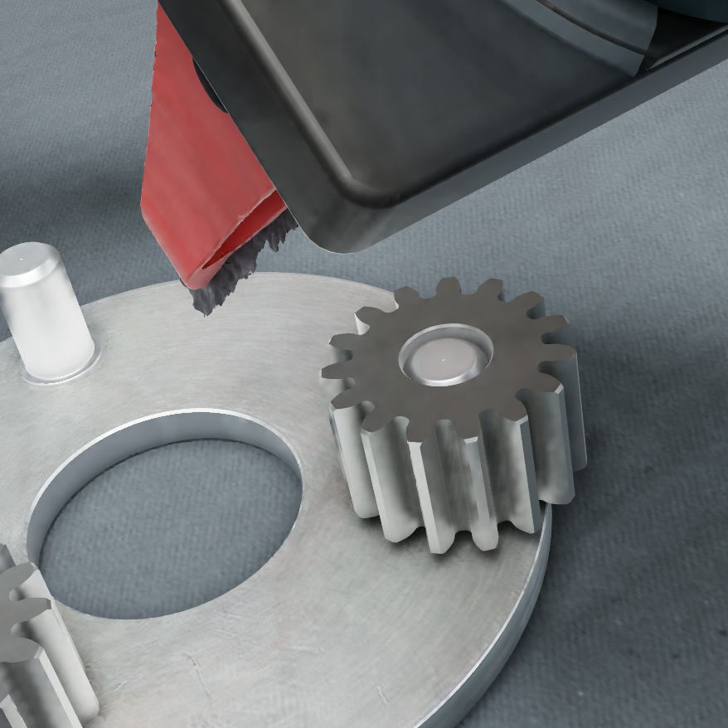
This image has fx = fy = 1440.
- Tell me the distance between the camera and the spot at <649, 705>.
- Approx. 22.0 cm.
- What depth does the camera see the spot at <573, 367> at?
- Approx. 23.2 cm.
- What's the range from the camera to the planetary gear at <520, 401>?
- Approx. 22.5 cm.
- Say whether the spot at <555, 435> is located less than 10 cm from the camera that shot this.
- No.
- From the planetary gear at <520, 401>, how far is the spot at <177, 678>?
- Approx. 7.0 cm.
